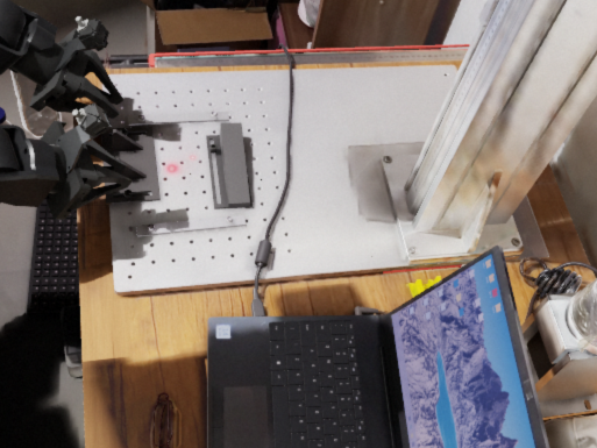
How far away does the silver column @ 553,34 sit from the point where this was shot in cm? Roughly is fine.
Answer:
78
Estimate how far from the lens the perforated plate @ 327,123 is. [cm] Roughly is fine.
Answer:
118
If you measured straight from the silver column @ 553,34 to the eyeglasses @ 165,407 with a ruler, what would you get in cm? Roughly is fine.
Answer:
59
Can you tell how far the eyeglasses @ 165,407 is from the camera in cm? Roughly is fine.
Answer:
93
Give the depth of the spot at pixel 260,256 relative to the camera. [cm] Roughly is fine.
Answer:
103
